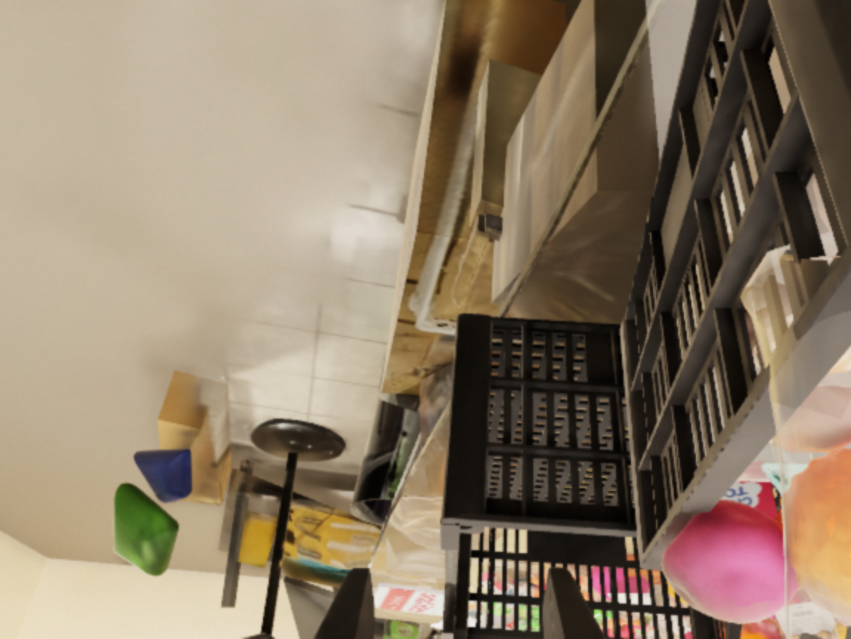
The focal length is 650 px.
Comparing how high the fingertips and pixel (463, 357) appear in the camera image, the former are lower.
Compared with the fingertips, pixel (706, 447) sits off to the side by 3 inches right.
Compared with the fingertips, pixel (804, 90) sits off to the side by 3 inches right.
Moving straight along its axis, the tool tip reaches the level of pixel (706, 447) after 4 inches.
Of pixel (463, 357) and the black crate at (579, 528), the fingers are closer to the black crate at (579, 528).
